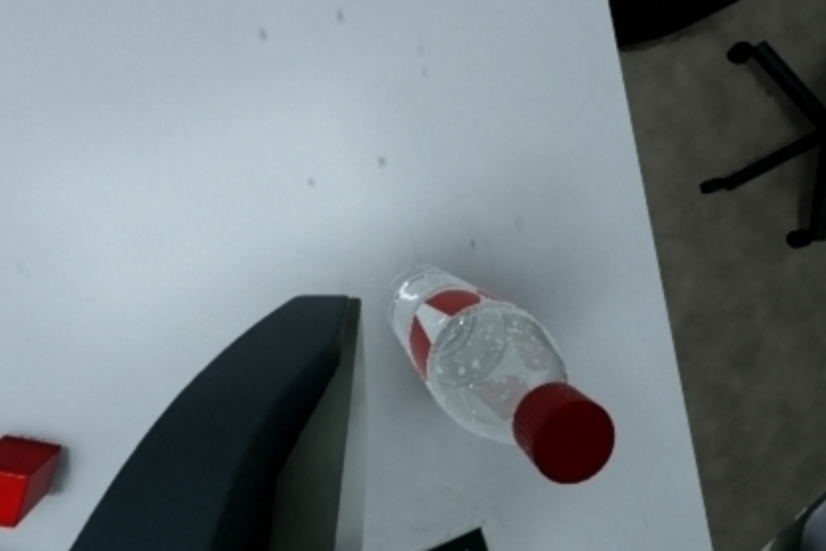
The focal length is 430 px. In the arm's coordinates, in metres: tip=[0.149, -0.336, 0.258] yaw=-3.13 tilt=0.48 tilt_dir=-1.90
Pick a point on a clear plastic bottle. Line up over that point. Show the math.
Clear plastic bottle: at (451, 320)
Where the gripper would land: (353, 270)
Offset right in the picture ≈ 0.035 m
Offset up in the picture ≈ -0.004 m
Picture right, in the arm's axes = (cos(yaw), sin(yaw)) = (cos(-3.13), sin(-3.13)) = (-1.000, -0.012)
Picture up, in the arm's axes = (-sin(yaw), cos(yaw)) = (0.012, -1.000)
Move = offset right * picture right + offset up * picture up = 0.035 * (-1.000, -0.012) + (-0.004) * (0.012, -1.000) = (-0.035, 0.004) m
New position = tip + move = (0.149, -0.336) + (-0.035, 0.004) = (0.114, -0.332) m
Length of the move = sqrt((-0.035)^2 + 0.004^2) = 0.035 m
Lined up to begin with (within 0.02 m)? 0.035 >= 0.02, so no
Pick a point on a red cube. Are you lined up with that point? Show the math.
Red cube: at (20, 480)
Where the gripper would land: (353, 270)
Offset right in the picture ≈ -0.229 m
Offset up in the picture ≈ -0.133 m
Picture right, in the arm's axes = (cos(yaw), sin(yaw)) = (cos(-3.13), sin(-3.13)) = (-1.000, -0.012)
Picture up, in the arm's axes = (-sin(yaw), cos(yaw)) = (0.012, -1.000)
Move = offset right * picture right + offset up * picture up = -0.229 * (-1.000, -0.012) + (-0.133) * (0.012, -1.000) = (0.227, 0.136) m
New position = tip + move = (0.149, -0.336) + (0.227, 0.136) = (0.376, -0.200) m
Length of the move = sqrt(0.227^2 + 0.136^2) = 0.265 m
Lined up (within 0.02 m)? 0.265 >= 0.02, so no
